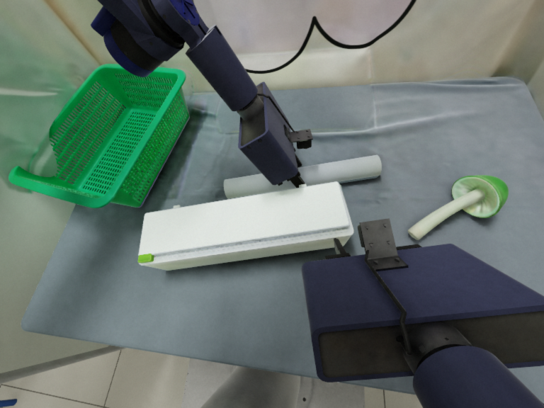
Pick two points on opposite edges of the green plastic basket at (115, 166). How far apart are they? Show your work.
Actual size ≈ 25.4 cm
Opposite edges: (63, 108), (164, 163)
Size in pixels = sqrt((164 - 63)^2 + (163 - 108)^2) = 115 px
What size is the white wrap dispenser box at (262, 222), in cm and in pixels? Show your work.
Actual size ≈ 33.6 cm
Opposite edges: (140, 240), (348, 211)
Size in pixels = sqrt((348 - 140)^2 + (240 - 211)^2) = 210 px
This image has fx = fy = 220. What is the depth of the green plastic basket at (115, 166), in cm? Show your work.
Distance from the camera = focal length * actual size / size in pixels = 220 * 25.4 / 115 = 48.6 cm
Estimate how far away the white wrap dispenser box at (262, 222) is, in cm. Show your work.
Distance from the camera = focal length * actual size / size in pixels = 220 * 33.6 / 210 = 35.2 cm
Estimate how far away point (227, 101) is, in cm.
28.7
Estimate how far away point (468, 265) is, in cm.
17.2
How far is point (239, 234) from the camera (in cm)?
33.8
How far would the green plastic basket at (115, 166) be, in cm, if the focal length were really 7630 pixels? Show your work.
Distance from the camera = focal length * actual size / size in pixels = 7630 * 25.4 / 115 = 1685.2 cm
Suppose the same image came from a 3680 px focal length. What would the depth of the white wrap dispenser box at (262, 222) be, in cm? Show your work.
Distance from the camera = focal length * actual size / size in pixels = 3680 * 33.6 / 210 = 588.8 cm
